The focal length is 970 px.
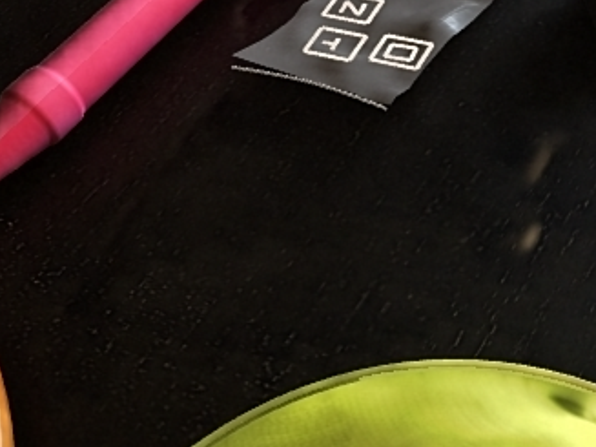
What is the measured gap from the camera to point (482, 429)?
0.251m

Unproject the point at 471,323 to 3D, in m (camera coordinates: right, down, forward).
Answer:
(0.053, 0.031, 0.292)

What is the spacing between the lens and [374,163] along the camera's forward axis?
13.68 inches

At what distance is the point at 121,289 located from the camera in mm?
334

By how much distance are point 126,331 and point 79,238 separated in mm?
49

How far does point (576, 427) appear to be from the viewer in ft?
0.778

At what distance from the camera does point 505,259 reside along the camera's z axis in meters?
0.305

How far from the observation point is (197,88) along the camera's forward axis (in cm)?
39.7

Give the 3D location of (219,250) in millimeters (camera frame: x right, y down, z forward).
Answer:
(-26, 9, 336)

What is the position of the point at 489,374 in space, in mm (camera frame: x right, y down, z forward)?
(48, 38, 239)

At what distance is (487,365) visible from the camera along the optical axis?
9.28 inches

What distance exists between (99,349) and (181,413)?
0.040m

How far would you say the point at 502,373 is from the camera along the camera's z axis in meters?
0.235

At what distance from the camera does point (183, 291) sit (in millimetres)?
327
